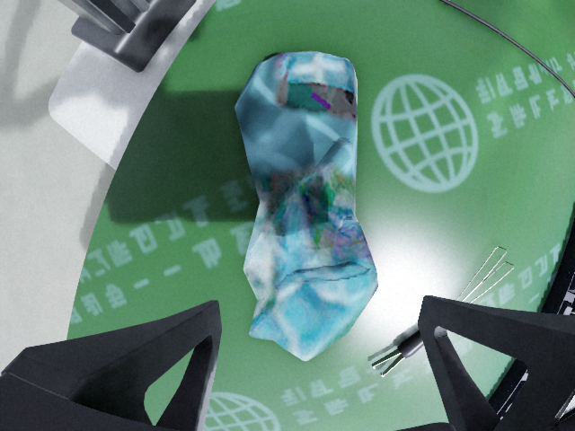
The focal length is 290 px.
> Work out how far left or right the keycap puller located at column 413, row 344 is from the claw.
8 centimetres right.
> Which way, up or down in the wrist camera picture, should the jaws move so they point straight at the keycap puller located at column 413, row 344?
Looks like down.
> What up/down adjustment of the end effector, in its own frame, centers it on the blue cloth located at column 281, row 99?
The up/down move of the end effector in its own frame that lines it up with the blue cloth located at column 281, row 99 is 9 centimetres up.
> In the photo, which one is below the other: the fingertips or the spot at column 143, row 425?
In the photo, the spot at column 143, row 425 is below the fingertips.
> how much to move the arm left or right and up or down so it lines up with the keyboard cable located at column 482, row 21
Move the gripper 14 centimetres right and 17 centimetres up.
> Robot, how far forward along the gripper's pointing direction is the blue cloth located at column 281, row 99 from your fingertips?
Around 8 centimetres forward.
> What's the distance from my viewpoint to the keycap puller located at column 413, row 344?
Its depth is about 18 centimetres.
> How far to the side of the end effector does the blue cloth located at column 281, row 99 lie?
Estimate: 2 centimetres left.
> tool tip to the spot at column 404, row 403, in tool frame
9 centimetres right, 14 centimetres down and 6 centimetres forward, gripper frame.
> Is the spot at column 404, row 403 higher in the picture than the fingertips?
No.
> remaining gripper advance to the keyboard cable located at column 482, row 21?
I'd say 10 centimetres.
